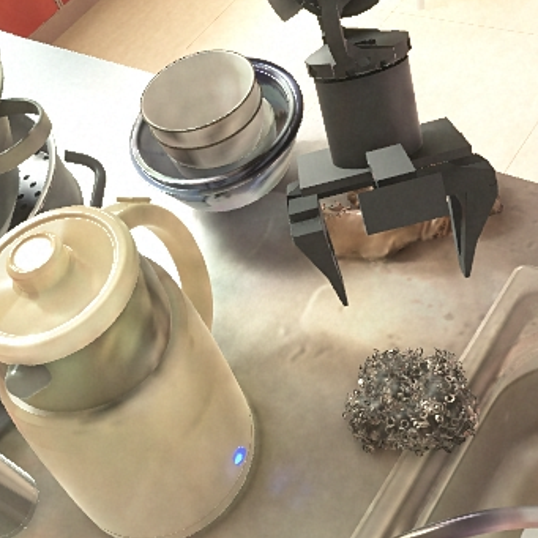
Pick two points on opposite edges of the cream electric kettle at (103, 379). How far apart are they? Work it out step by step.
Real size: about 14.3 cm
Edges: (14, 423), (211, 327)
Size in the image = sqrt((211 - 14)^2 + (423 - 327)^2) = 219 px
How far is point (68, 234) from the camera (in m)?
0.418
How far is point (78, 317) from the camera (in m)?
0.376
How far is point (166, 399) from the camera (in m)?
0.429
